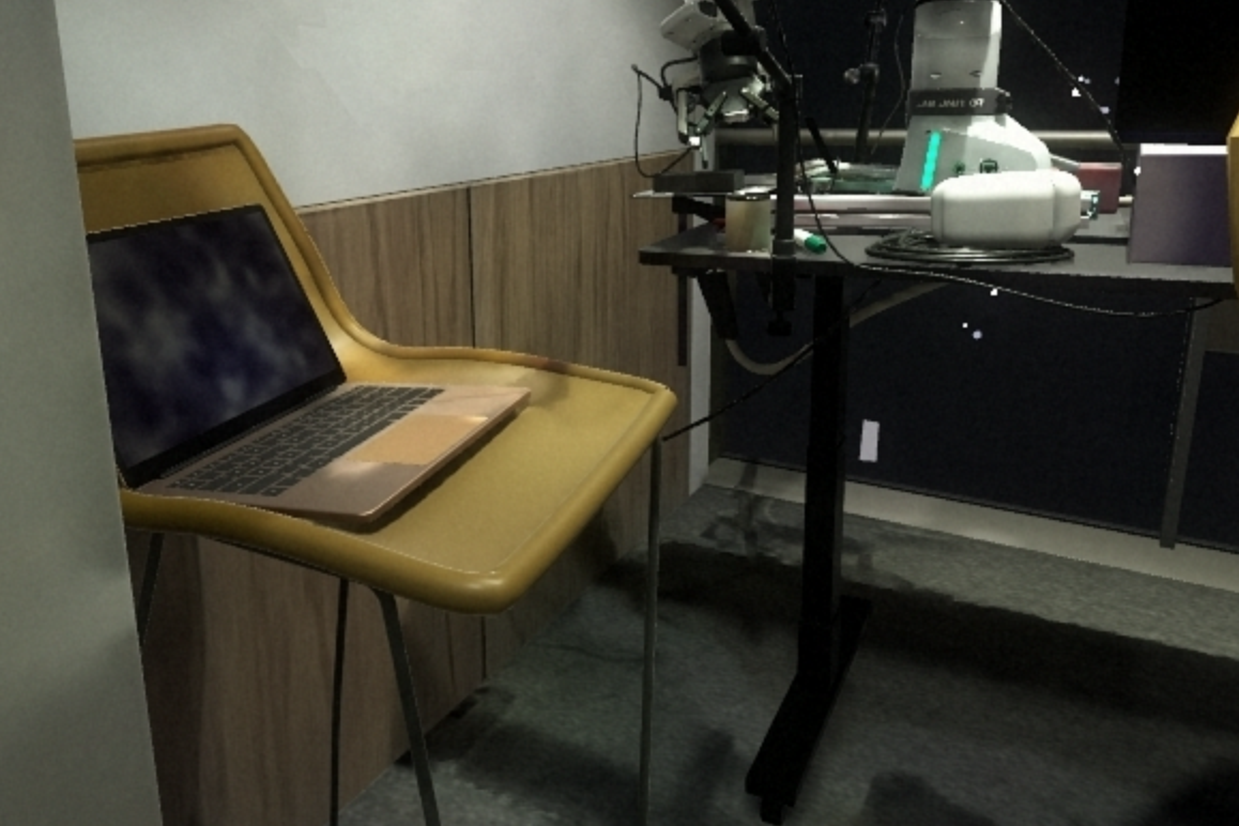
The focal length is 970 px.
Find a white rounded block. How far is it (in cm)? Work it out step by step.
Location: (1032, 193)
Edge pixels: (1005, 173), (1005, 247)
Size in the image = 247 - 173 = 74 px
True size ~ 8.4 cm
Distance from the camera = focal length * true size / size in the image = 970 * 8.4 / 74 = 110.1 cm
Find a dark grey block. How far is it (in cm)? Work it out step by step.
Location: (730, 176)
Edge pixels: (652, 183), (744, 180)
Size in the image = sqrt((744 - 652)**2 + (183 - 180)**2) = 92 px
True size ~ 13.3 cm
Distance from the camera = focal length * true size / size in the image = 970 * 13.3 / 92 = 140.2 cm
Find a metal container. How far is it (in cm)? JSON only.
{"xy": [745, 219], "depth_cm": 121.8}
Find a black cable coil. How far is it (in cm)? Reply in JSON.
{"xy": [1043, 255], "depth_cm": 110.6}
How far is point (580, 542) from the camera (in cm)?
204.0
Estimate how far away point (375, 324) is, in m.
1.399
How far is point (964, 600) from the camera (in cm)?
201.8
